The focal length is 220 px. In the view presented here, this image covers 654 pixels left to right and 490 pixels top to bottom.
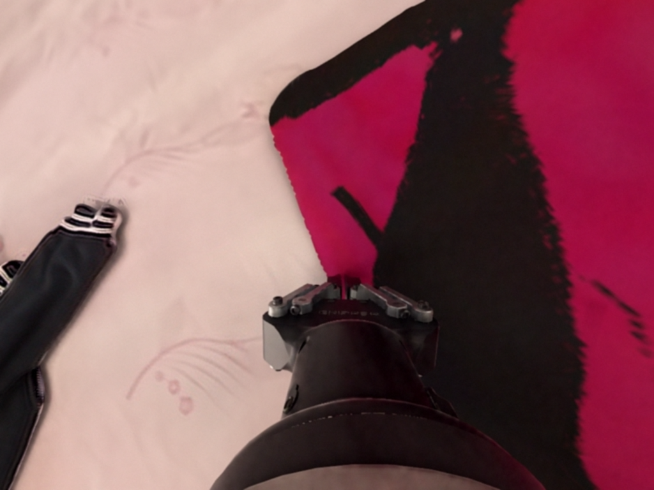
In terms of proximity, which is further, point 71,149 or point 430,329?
point 71,149

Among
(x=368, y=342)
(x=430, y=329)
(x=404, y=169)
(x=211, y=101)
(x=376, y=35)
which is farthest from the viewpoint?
(x=211, y=101)

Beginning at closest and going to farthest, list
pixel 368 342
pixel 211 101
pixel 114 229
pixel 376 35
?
pixel 368 342 < pixel 376 35 < pixel 114 229 < pixel 211 101

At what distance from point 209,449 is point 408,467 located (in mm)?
308

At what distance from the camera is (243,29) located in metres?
0.333

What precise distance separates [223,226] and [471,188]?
28.7cm

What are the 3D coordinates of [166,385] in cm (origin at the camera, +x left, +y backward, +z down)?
(18.5, -25.0, 16.2)

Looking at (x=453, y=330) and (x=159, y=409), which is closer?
(x=453, y=330)

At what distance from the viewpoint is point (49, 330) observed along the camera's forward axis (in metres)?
0.269

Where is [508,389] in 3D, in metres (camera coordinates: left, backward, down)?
(-0.155, -0.186, 0.124)

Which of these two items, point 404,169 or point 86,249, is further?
point 86,249

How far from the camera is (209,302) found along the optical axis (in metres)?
0.262

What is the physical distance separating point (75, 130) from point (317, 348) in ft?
1.794

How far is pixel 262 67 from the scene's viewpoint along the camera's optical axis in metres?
0.314

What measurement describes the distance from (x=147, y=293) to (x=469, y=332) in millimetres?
373

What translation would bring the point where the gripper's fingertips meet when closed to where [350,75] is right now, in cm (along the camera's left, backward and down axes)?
(-1.3, -3.2, -23.9)

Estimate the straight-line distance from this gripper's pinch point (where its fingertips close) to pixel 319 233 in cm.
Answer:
5.4

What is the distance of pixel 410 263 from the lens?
0.714 feet

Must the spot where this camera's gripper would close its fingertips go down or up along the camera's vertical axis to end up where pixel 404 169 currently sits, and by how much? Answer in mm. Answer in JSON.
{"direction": "up", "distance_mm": 114}

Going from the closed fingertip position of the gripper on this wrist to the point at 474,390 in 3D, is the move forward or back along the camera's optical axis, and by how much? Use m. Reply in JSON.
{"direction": "back", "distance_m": 0.041}

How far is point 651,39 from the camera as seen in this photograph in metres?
0.204

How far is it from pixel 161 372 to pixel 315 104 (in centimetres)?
36.9

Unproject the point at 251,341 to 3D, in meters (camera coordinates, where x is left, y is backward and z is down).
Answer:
(0.084, -0.243, 0.108)

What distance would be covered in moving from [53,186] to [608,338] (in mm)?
698

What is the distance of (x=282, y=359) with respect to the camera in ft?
0.341

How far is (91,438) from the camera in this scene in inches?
9.99

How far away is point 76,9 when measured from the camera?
414mm
